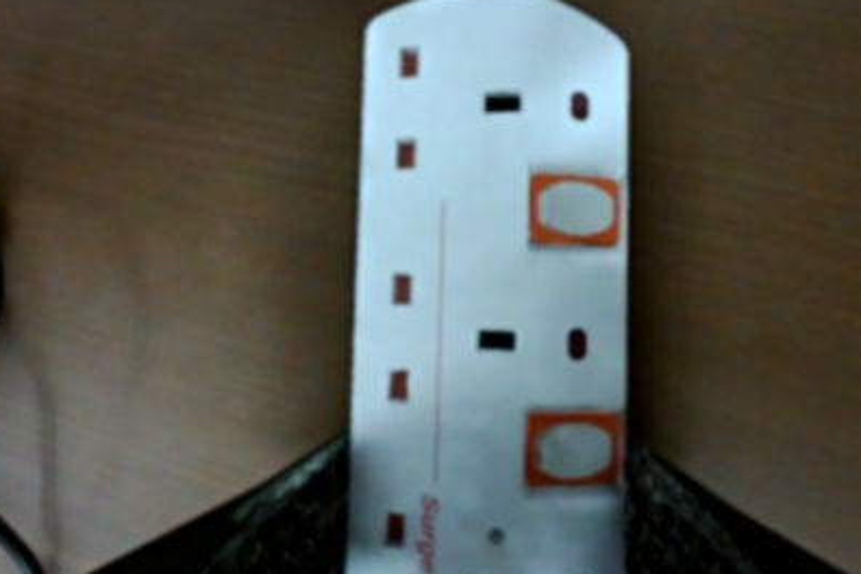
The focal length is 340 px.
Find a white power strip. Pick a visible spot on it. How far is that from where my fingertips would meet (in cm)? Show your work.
Where the fingertips would meet: at (487, 449), depth: about 9.5 cm
White power strip: at (514, 481), depth: about 7.4 cm
Forward = object depth - fingertip depth = 7.4 - 9.5 = -2.1 cm
Right of the fingertips: about 0.4 cm
Down from the fingertips: about -0.1 cm
Straight-line distance = sqrt(forward^2 + right^2 + down^2) = sqrt((-2.1)^2 + 0.4^2 + (-0.1)^2) = 2.1 cm
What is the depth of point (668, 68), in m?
0.101
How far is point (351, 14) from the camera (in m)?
0.115
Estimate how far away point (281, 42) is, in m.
0.118
